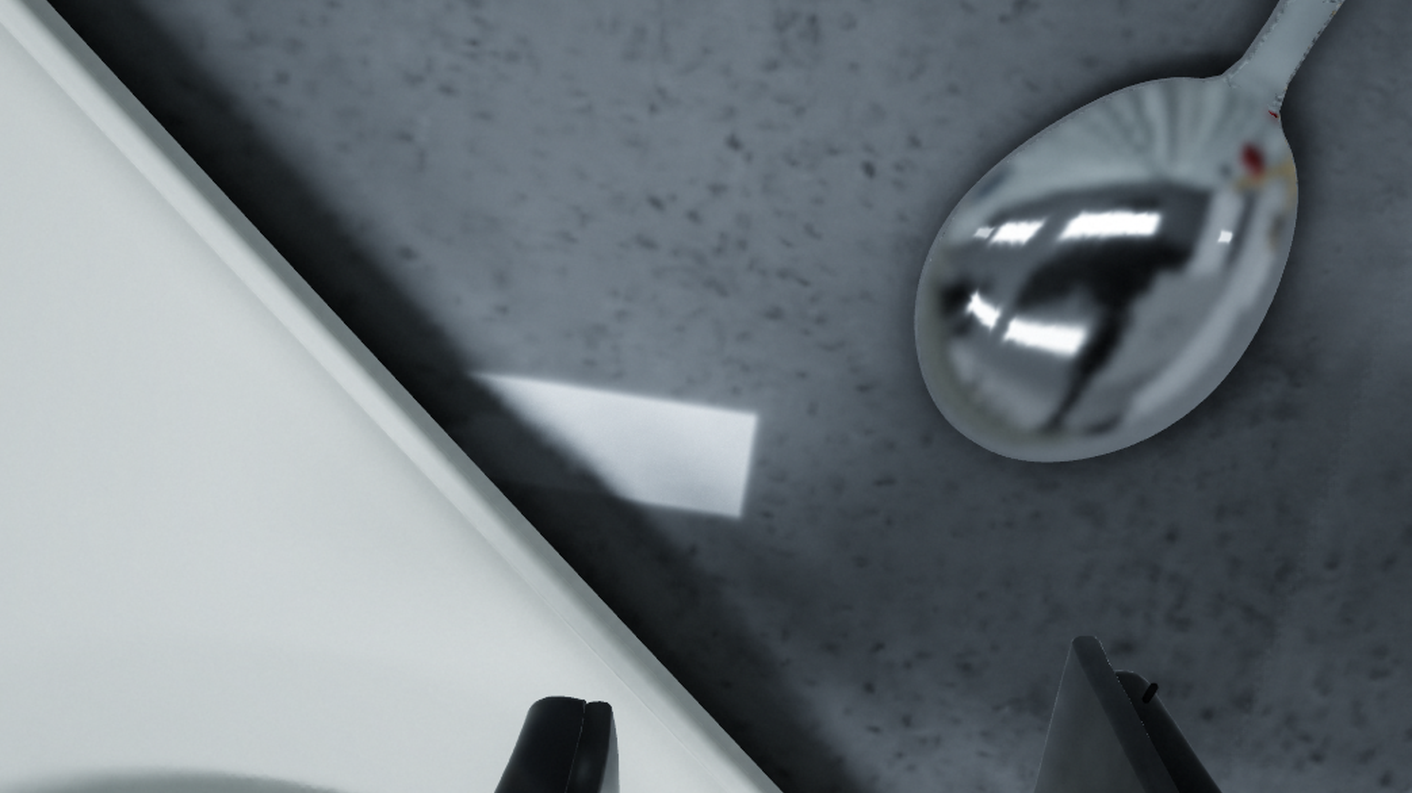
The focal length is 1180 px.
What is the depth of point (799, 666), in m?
0.162
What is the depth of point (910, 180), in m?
0.141
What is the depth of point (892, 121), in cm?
13.9
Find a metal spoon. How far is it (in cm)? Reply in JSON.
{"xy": [1189, 196], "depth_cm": 12.3}
